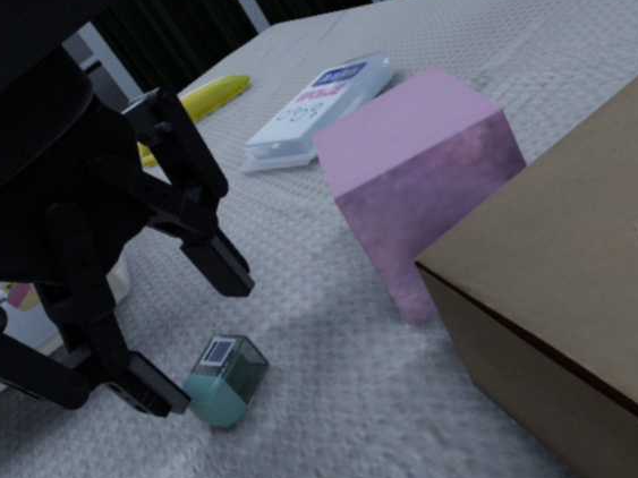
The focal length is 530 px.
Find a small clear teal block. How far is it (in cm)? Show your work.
Pixel: (228, 359)
Edges: (205, 347), (261, 379)
Span in pixels = √((261 - 205)² + (379 - 347)²) = 64 px
Actual span ≈ 3.0 cm
Distance = focal length · actual span / span in pixels = 530 · 3.0 / 64 = 24.8 cm
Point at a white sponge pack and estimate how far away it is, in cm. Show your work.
Pixel: (283, 135)
Edges: (258, 171), (387, 50)
Span in pixels = √((387 - 258)² + (171 - 50)²) = 177 px
Actual span ≈ 14.8 cm
Distance = focal length · actual span / span in pixels = 530 · 14.8 / 177 = 44.3 cm
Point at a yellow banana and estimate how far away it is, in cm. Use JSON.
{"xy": [230, 85], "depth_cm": 69.7}
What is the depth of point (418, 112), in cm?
22.0
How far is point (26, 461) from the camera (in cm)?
30.4
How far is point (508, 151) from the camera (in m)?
0.194
